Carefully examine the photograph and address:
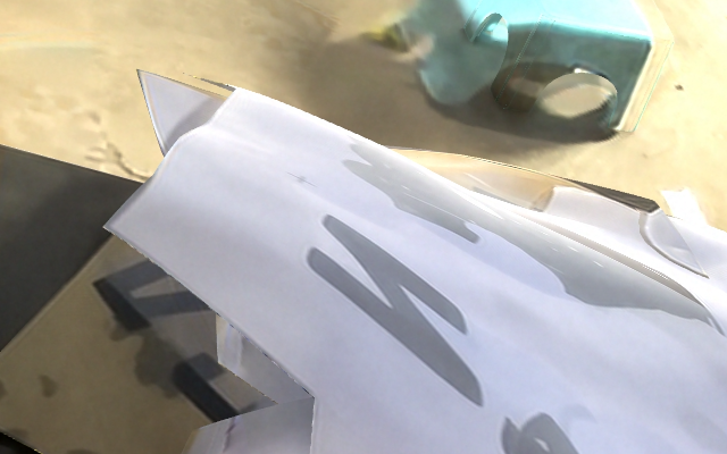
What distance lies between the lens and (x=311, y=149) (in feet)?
1.839

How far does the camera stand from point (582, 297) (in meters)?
0.575

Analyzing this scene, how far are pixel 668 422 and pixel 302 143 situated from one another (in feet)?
0.436

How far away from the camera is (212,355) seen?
0.577 metres

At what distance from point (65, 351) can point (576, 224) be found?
227mm

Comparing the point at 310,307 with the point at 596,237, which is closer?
the point at 310,307

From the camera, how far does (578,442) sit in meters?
0.495

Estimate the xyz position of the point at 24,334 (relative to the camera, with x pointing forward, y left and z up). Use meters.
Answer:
(0.557, 0.098, -0.031)

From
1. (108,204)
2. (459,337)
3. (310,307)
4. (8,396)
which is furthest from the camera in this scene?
(108,204)

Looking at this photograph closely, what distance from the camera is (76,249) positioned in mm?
597

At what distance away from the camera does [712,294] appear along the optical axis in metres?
0.681

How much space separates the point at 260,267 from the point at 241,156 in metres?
0.064

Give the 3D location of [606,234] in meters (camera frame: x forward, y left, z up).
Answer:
(0.710, -0.090, -0.003)

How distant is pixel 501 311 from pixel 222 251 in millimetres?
104

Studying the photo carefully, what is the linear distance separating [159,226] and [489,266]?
132mm

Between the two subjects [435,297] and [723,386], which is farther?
[723,386]

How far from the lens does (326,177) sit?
21.06 inches

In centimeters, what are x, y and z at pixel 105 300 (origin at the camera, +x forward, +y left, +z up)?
(58.1, 7.8, -2.2)

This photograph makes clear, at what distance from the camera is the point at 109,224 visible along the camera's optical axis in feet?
1.424

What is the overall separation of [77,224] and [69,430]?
0.094 meters

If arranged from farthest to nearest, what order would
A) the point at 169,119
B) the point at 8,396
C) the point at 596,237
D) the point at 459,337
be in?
the point at 596,237 > the point at 169,119 > the point at 8,396 > the point at 459,337

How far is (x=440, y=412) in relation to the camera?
46.5 centimetres

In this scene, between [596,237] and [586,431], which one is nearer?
[586,431]
